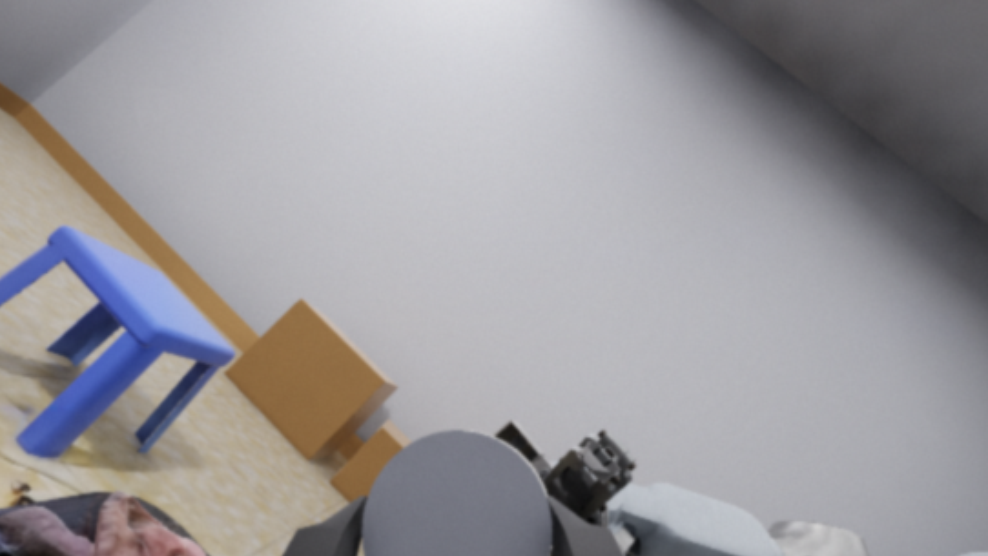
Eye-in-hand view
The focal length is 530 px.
Question: Please work out how wide the carton located at (x=327, y=389) is.
[A] 1.6 ft [B] 1.1 ft [C] 0.5 ft [D] 0.7 ft
Answer: A

Question: The carton located at (x=327, y=389) from the blue plastic stool located at (x=159, y=314), distance?
[A] 2.2 ft [B] 3.4 ft
Answer: B

Question: Depth to the blue plastic stool, please.
[A] 4.6 ft [B] 1.8 ft [C] 2.9 ft [D] 7.3 ft
Answer: C

Question: What is the depth value of the carton located at (x=327, y=389)?
[A] 2.8 ft [B] 1.8 ft [C] 6.2 ft [D] 4.1 ft
Answer: C

